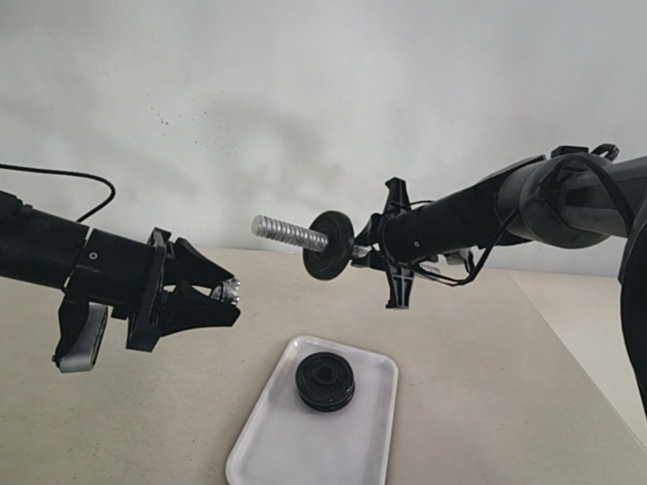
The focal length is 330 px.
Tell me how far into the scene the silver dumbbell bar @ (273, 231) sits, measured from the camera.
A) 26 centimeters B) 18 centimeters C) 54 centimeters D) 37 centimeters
D) 37 centimeters

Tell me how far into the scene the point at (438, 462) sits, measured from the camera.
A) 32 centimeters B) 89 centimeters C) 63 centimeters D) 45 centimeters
D) 45 centimeters

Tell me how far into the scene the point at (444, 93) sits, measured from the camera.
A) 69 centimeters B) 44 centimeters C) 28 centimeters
A) 69 centimeters

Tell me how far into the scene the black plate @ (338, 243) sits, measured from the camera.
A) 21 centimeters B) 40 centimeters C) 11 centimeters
B) 40 centimeters

